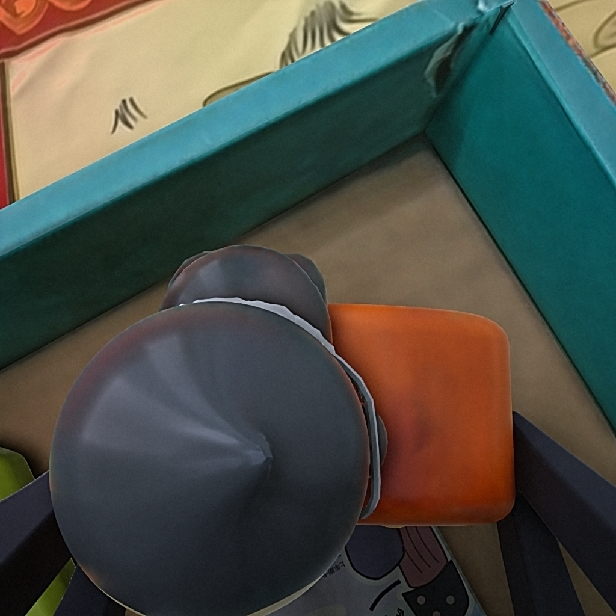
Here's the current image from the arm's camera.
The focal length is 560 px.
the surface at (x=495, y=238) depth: 16.0 cm.
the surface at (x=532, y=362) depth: 15.5 cm.
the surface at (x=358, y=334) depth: 7.9 cm.
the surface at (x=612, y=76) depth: 17.5 cm.
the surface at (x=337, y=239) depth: 16.3 cm.
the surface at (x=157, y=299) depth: 16.1 cm.
